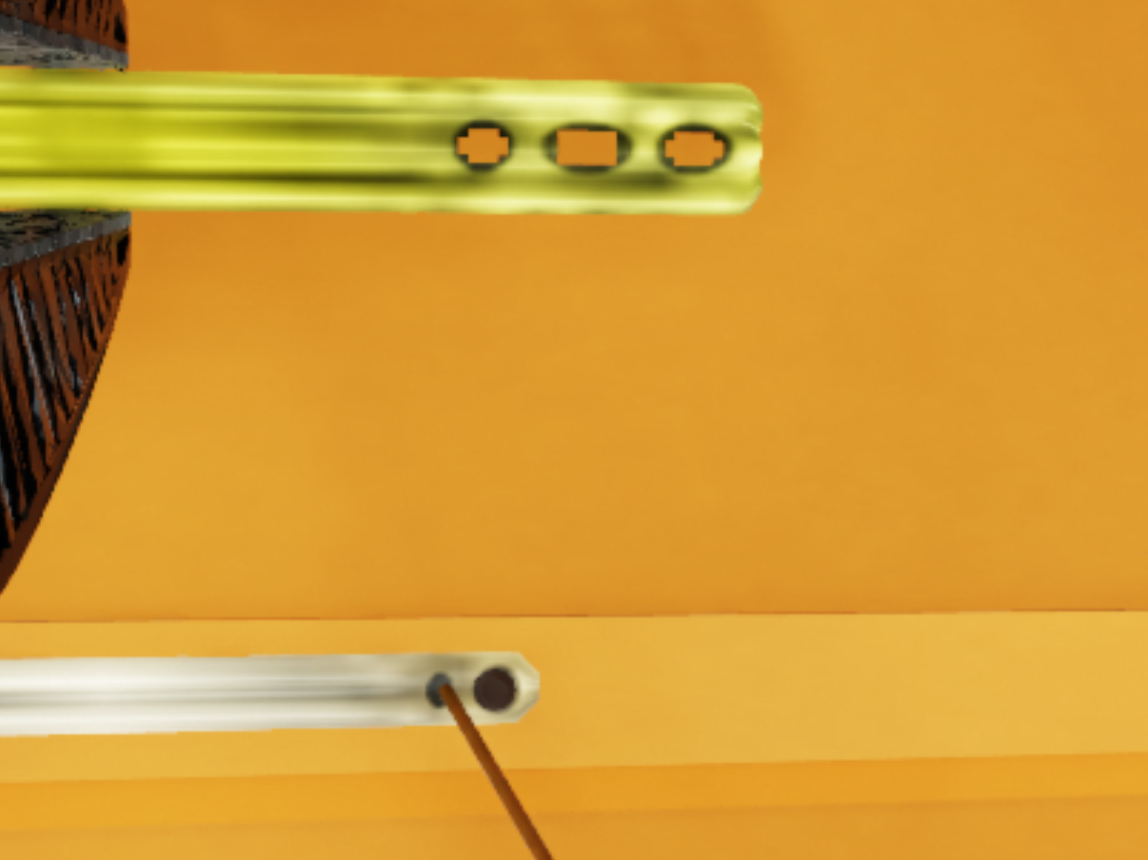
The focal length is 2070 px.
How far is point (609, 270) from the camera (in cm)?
25.5
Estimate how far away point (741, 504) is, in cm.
26.1
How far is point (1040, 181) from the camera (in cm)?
26.6
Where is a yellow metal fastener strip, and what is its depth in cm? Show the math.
Position in the image: (406, 130)
Edge pixels: (308, 210), (310, 74)
Size in the image = √((310 - 308)² + (210 - 74)²) = 136 px
Actual size ≈ 1.3 cm
Depth = focal length · actual size / size in the image = 2070 · 1.3 / 136 = 19.8 cm
